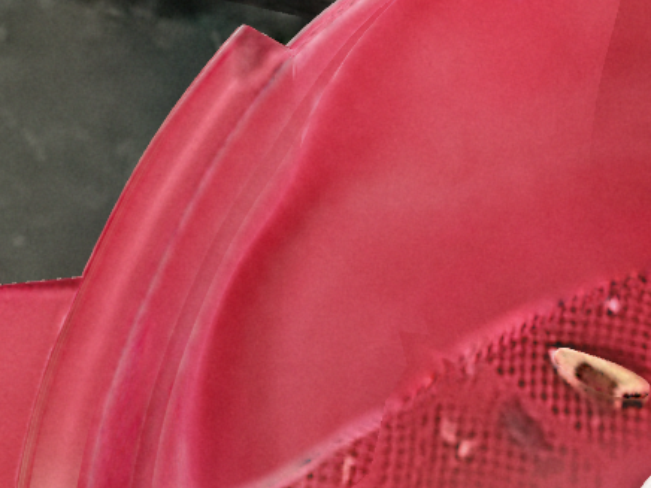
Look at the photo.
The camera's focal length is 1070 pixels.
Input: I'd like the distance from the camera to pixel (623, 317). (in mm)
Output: Pixel (623, 317) sits about 258 mm away.
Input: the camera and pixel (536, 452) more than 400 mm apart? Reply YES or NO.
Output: NO.
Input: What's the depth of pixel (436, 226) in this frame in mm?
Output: It's about 253 mm away.
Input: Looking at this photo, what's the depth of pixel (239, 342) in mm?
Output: 235 mm.
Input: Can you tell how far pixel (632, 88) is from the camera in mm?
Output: It's roughly 248 mm from the lens.
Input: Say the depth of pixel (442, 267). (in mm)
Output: The depth is 255 mm.
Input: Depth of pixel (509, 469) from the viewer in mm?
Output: It's 248 mm away.
